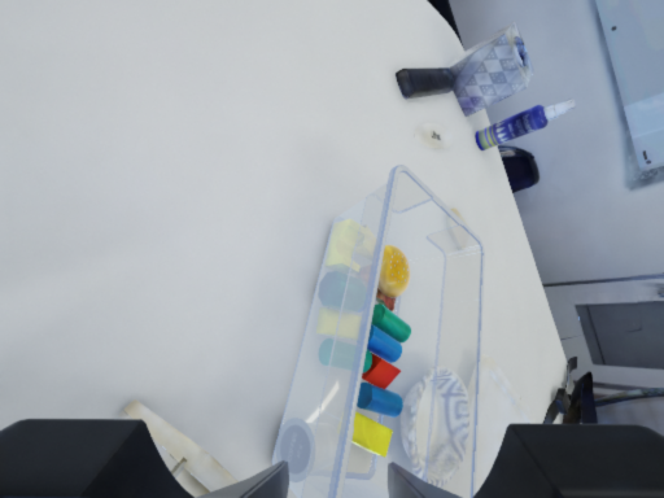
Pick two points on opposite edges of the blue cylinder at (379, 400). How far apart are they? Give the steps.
True size ≈ 2.7 cm
Edge pixels: (376, 412), (384, 389)
Size in the image = √((384 − 376)² + (412 − 389)²) = 24 px
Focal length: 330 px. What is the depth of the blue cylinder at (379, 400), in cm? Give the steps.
Distance from the camera = focal length × true size ÷ size in the image = 330 × 2.7 ÷ 24 = 37.1 cm
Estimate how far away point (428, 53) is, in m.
0.690
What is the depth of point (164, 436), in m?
0.179
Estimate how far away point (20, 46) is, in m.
0.239
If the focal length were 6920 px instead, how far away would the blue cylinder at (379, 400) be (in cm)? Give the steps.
Distance from the camera = focal length × true size ÷ size in the image = 6920 × 2.7 ÷ 24 = 778.5 cm
